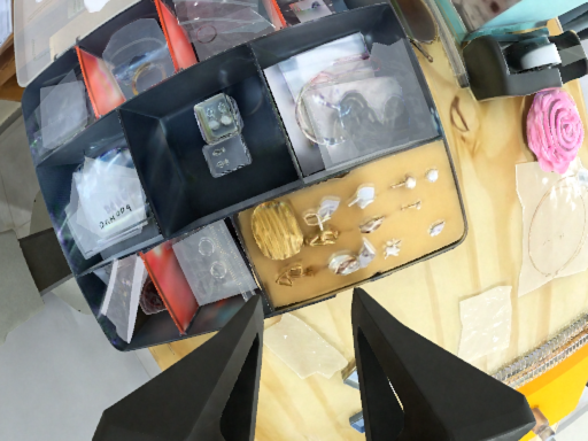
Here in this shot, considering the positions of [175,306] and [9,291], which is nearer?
[175,306]

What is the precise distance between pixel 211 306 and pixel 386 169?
128mm

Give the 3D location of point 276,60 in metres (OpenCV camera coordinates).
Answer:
(-0.010, -0.091, 0.151)

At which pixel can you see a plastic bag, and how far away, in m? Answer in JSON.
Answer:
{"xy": [312, 349], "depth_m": 0.197}

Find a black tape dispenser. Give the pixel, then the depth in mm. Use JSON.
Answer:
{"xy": [495, 54], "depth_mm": 131}

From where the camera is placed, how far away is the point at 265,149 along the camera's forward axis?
6.86 inches

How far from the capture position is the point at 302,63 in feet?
0.464

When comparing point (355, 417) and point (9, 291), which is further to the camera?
point (9, 291)

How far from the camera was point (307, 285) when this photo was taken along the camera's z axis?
141 millimetres

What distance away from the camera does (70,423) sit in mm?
714

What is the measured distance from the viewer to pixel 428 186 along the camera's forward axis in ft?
0.428

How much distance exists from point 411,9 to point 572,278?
0.911 feet

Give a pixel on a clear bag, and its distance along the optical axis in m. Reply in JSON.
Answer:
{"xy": [333, 101], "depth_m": 0.137}

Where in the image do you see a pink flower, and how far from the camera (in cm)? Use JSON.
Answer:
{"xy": [546, 123], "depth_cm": 15.0}

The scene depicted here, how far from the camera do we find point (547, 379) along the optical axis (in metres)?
0.193

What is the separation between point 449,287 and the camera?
0.195 meters

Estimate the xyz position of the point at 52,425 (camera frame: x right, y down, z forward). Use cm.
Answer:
(-87.2, 73.9, 62.8)

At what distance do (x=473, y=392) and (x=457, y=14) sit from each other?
0.712 feet

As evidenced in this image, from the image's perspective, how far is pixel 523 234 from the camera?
18.6 centimetres

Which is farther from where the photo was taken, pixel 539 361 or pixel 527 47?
pixel 539 361

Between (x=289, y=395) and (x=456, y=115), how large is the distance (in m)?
0.246
